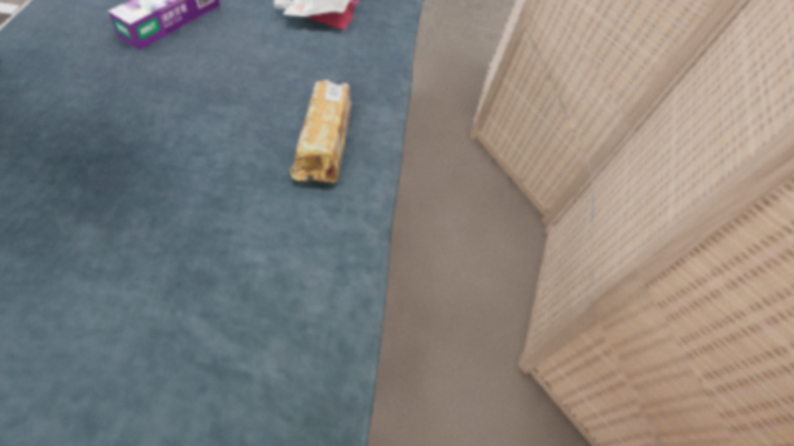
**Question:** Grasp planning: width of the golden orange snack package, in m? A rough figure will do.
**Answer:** 0.06 m

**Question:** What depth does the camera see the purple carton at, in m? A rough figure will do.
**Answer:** 0.67 m

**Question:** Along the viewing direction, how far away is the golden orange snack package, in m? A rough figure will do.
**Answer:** 0.59 m

